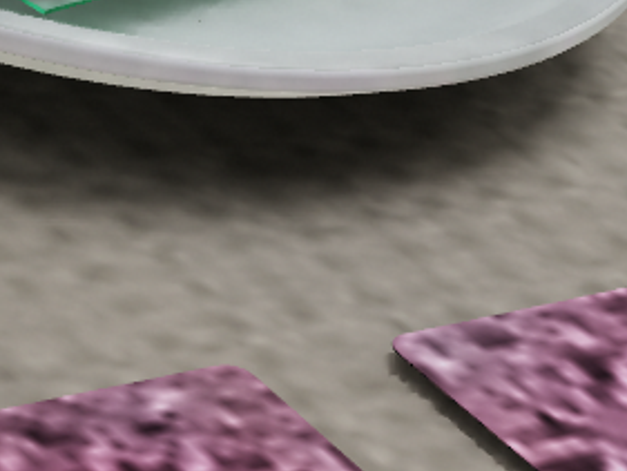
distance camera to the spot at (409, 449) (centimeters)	51
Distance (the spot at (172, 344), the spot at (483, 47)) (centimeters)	7
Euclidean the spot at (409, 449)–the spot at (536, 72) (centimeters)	11
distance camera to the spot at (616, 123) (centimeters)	60
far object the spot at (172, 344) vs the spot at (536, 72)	spot at (536, 72)
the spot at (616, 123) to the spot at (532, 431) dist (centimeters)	9
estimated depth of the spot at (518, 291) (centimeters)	55
